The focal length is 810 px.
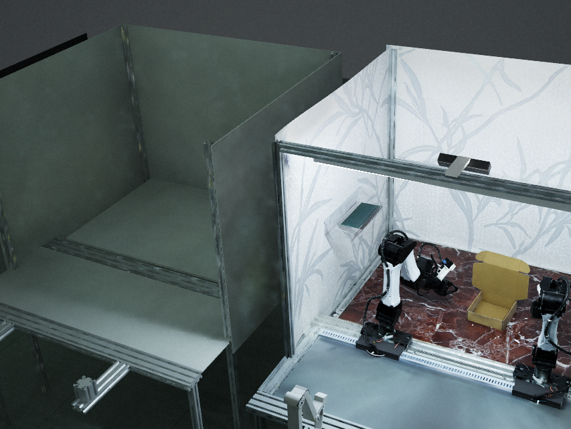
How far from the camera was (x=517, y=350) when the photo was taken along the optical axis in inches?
123.43

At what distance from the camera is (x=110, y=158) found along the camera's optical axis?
14.149 feet

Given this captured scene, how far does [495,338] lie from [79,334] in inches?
66.21

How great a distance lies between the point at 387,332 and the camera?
125.13 inches

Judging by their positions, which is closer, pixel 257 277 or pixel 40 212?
pixel 257 277

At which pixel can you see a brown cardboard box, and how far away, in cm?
[503,269], 327.5 cm

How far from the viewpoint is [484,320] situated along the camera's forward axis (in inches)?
128.51

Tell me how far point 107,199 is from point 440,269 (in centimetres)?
192.4

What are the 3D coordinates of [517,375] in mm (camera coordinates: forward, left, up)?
(2966, -850, -587)

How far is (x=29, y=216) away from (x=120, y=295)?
662 mm

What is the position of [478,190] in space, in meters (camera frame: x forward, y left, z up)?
(2.440, -0.580, 0.073)

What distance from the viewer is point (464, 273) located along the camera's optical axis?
11.822ft

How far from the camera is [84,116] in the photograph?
13.335 feet

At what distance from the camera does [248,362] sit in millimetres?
4319

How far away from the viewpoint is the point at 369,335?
322.0cm

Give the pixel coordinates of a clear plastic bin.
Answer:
(363, 192)

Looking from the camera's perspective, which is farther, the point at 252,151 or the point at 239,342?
the point at 239,342

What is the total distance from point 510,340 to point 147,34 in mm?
2318
